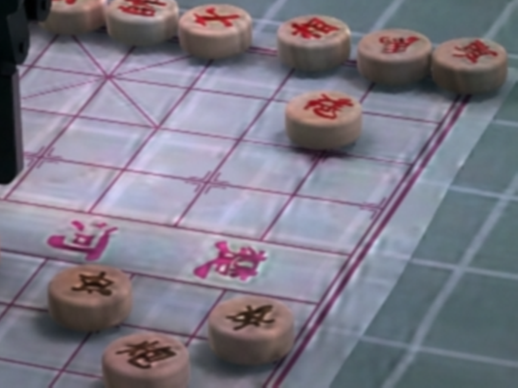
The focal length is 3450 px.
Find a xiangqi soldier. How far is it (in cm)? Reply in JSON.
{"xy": [251, 317], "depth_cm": 100.4}
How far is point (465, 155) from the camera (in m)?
1.112
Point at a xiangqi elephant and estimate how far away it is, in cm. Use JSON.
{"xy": [326, 49], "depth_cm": 116.3}
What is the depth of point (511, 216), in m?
1.076
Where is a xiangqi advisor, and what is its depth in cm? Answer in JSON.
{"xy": [223, 31], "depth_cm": 117.5}
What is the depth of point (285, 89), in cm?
116.0
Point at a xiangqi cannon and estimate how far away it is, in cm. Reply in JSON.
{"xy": [316, 115], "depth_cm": 111.6}
